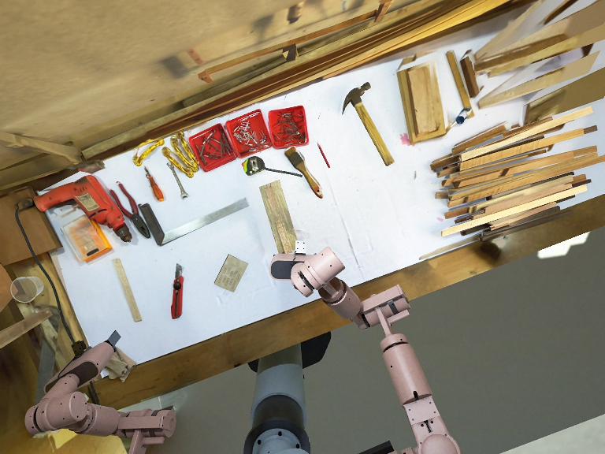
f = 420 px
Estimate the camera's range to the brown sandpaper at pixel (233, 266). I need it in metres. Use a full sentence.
From the viewpoint of this photo, the brown sandpaper at pixel (233, 266) is 1.31 meters away.
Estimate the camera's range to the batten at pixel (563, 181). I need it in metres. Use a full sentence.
From the viewpoint of this photo, the batten at pixel (563, 181) is 1.31 meters away.
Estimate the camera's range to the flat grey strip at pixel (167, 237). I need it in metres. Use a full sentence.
From the viewpoint of this photo, the flat grey strip at pixel (167, 237) is 1.30 meters away.
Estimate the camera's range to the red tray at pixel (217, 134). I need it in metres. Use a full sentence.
From the viewpoint of this photo, the red tray at pixel (217, 134) is 1.27 meters away.
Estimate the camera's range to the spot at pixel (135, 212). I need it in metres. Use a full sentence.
From the viewpoint of this photo, the spot at pixel (135, 212) is 1.28 meters away.
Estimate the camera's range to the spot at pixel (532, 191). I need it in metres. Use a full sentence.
From the viewpoint of this photo, the spot at pixel (532, 191) is 1.31 meters away.
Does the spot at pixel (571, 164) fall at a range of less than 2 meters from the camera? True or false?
True
